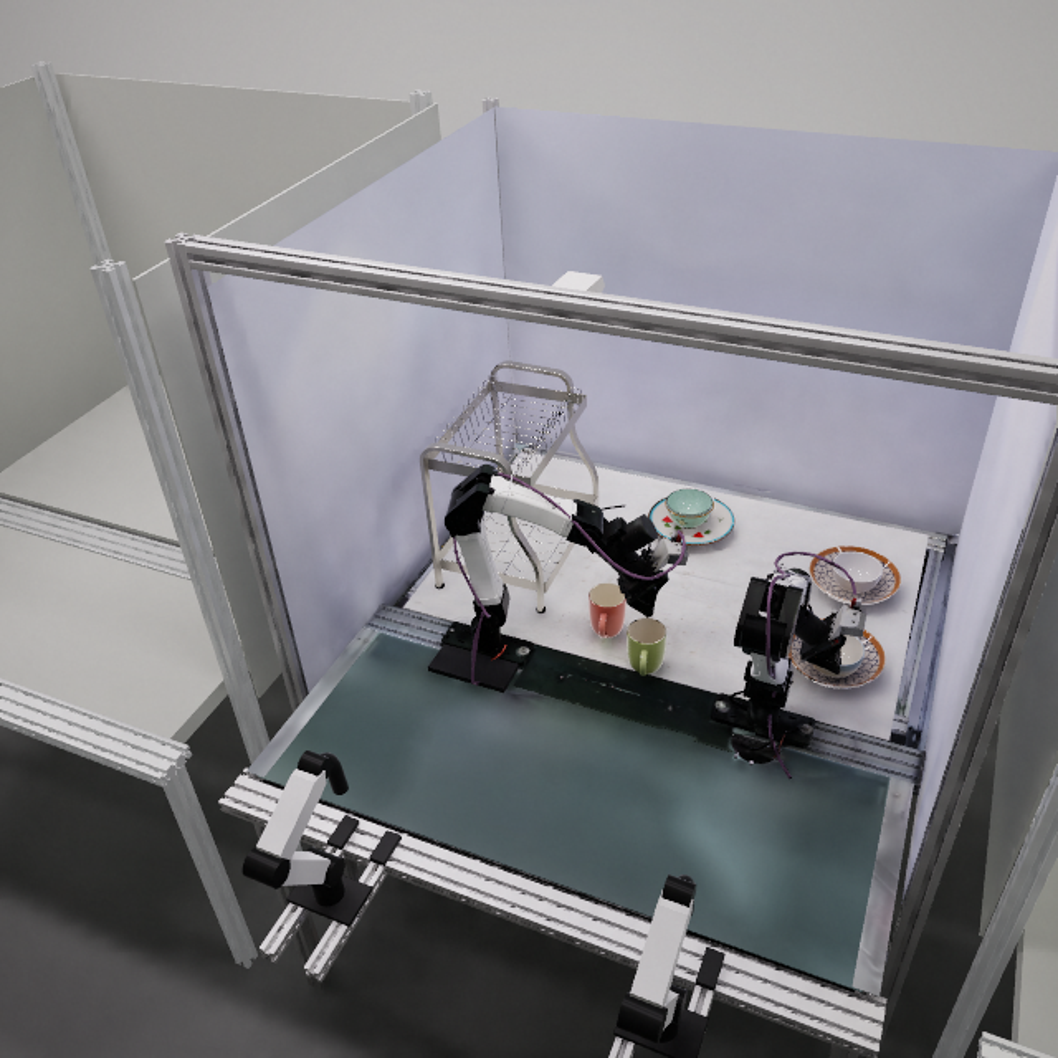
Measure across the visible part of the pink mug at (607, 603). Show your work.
Real size ≈ 11.9 cm
Endpoints: (607, 583), (607, 637)
Size in the image = 637 - 583 = 54 px
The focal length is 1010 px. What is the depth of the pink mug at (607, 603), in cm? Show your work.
Depth = focal length · real size / size in the image = 1010 · 11.9 / 54 = 222.6 cm
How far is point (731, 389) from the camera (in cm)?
253.2
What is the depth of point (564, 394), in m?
2.398
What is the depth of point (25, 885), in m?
2.689
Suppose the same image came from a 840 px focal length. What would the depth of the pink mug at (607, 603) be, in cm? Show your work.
Depth = focal length · real size / size in the image = 840 · 11.9 / 54 = 185.1 cm
